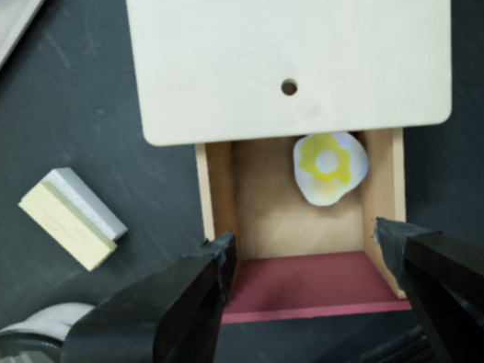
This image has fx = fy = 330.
Physically, the yellow block located at (80, 241) is about 0.074 m in length.
